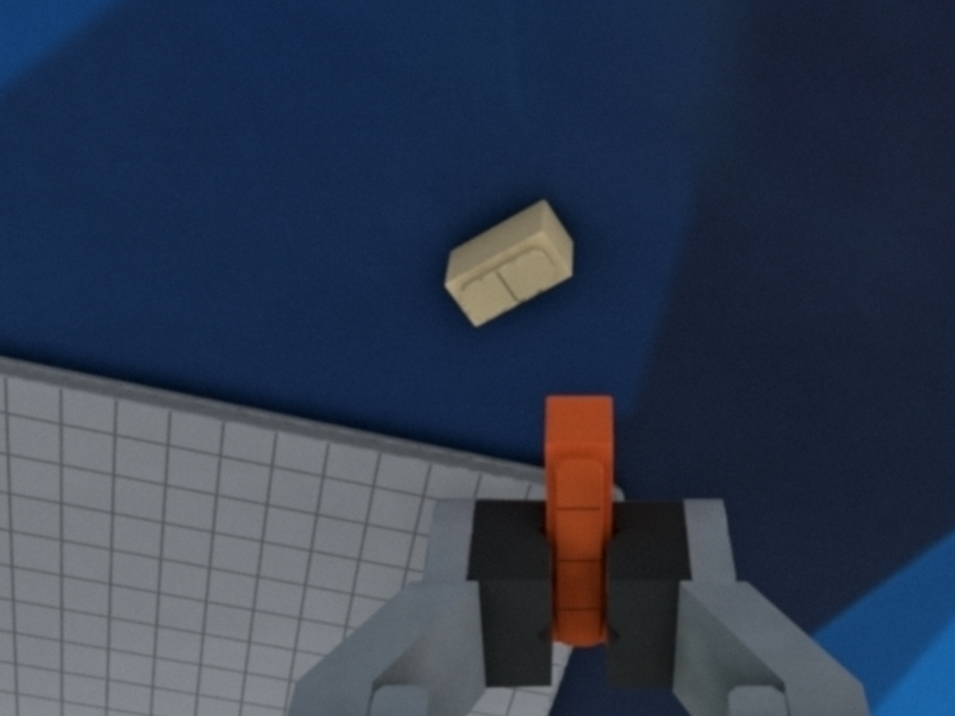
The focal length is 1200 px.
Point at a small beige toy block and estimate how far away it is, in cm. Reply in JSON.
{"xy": [480, 291], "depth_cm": 16.2}
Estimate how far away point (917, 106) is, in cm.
15.9
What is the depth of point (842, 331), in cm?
17.9
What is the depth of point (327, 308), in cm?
17.7
